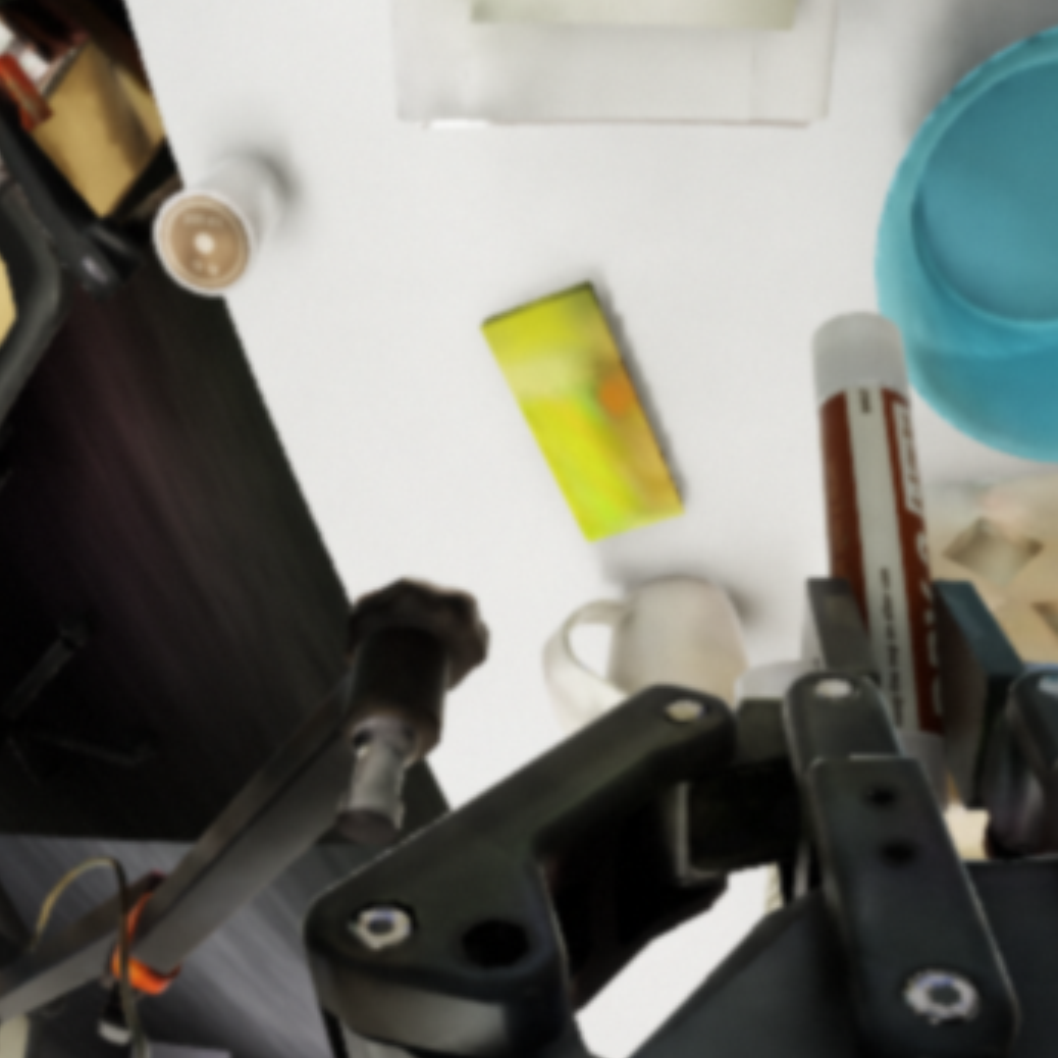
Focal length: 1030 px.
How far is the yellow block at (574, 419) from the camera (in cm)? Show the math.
Real size ≈ 5.1 cm
Endpoints: (534, 437), (636, 394)
Apparent size = sqrt((636 - 534)^2 + (437 - 394)^2) = 111 px
Depth = focal length * real size / apparent size = 1030 * 5.1 / 111 = 47.3 cm
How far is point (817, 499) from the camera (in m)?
0.499
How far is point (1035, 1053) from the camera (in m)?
0.070
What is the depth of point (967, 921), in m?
0.077
